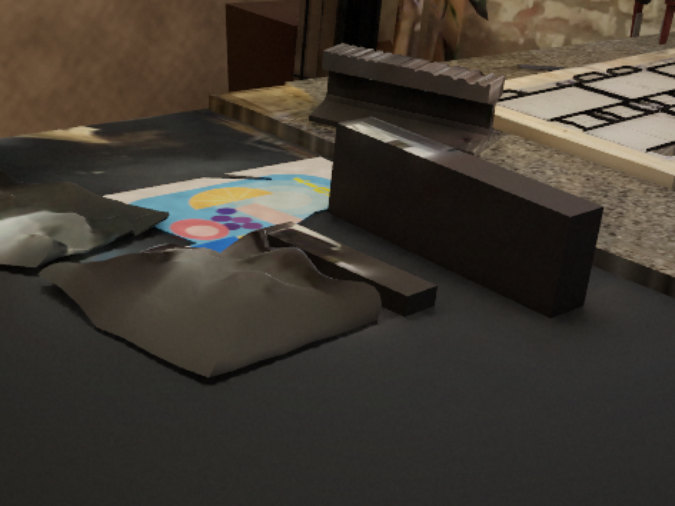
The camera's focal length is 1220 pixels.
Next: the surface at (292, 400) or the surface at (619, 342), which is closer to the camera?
The surface at (292, 400).
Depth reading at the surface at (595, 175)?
Approximately 1.57 meters.
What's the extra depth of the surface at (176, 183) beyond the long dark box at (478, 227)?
Approximately 0.20 meters.
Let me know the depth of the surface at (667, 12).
Approximately 2.09 meters.
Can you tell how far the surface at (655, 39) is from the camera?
Approximately 2.40 meters.
